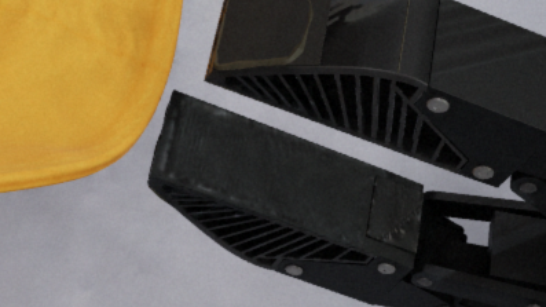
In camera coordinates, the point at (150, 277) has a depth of 37 centimetres.
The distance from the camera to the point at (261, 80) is 26 centimetres.
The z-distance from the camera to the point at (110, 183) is 37 centimetres.
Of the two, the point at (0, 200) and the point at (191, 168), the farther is the point at (0, 200).
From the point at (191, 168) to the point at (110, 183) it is 7 centimetres.
